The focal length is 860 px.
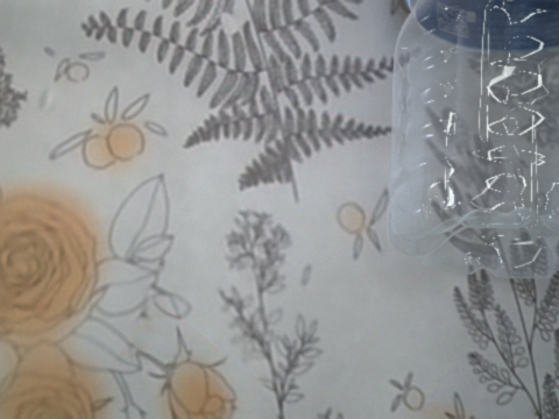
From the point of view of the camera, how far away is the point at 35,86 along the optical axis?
23.9 centimetres

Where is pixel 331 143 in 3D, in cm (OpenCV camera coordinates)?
(1.5, -1.9, 25.1)

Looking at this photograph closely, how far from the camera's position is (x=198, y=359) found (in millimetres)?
226

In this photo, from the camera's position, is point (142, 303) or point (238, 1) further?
point (238, 1)

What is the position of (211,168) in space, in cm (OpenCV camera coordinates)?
(-1.9, -1.2, 24.2)

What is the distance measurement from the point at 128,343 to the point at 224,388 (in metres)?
0.027

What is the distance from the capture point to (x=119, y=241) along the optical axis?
0.231 m

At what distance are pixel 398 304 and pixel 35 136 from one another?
0.362 feet

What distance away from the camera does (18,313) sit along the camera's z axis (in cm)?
22.1

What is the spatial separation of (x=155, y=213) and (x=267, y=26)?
0.067 metres

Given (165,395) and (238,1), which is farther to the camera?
(238,1)

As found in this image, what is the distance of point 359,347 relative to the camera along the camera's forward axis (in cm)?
23.5

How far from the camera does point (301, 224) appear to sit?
0.242 meters

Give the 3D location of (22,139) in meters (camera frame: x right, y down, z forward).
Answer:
(-0.070, -0.019, 0.234)

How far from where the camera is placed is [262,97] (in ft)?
0.824

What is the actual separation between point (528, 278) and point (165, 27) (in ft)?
0.418

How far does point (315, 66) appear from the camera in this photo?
0.843 ft

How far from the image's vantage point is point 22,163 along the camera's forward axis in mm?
233

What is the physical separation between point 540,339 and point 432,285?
3.4 cm

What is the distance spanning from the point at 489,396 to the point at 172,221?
0.099 meters
